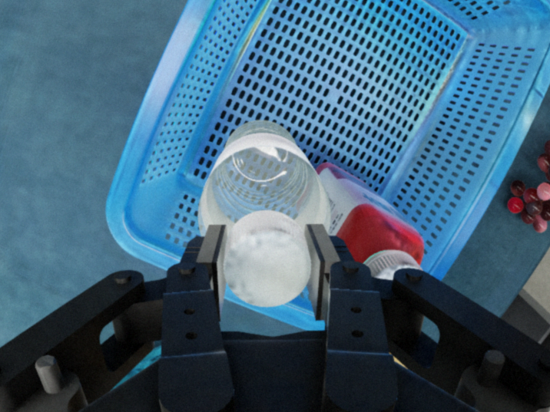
Q1. Give the depth of the spot at pixel <30, 231> relative to the camera.
A. 0.371 m
B. 0.812 m
C. 3.884 m
D. 1.776 m
A1. A.

Q2. Which would the camera see as farther away: the blue basket near <535, 28> or the spot at pixel <220, 293>?
A. the spot at pixel <220, 293>
B. the blue basket near <535, 28>
A2. B.

Q3. Tell me the distance between the spot at pixel <22, 295> and the blue basket near <535, 28>.
A. 2.715 m
B. 1.278 m
C. 0.601 m
A3. C.

Q4. So how far is the spot at pixel <128, 410> from the spot at pixel <30, 231>?
A. 0.242 m
B. 0.395 m
A4. B.

Q5. How far away does the spot at pixel <128, 410> sit from the point where this was shot?
A. 0.039 m
B. 0.059 m
A5. B.

Q6. distance from camera to the spot at pixel <22, 295>?
A. 0.719 m
B. 1.308 m
C. 0.395 m
A6. C.

Q7. Tell me how far into the scene the spot at pixel <328, 138> sits, measured from the camera.
A. 0.210 m
B. 0.365 m
C. 0.632 m
D. 1.096 m
A7. B.

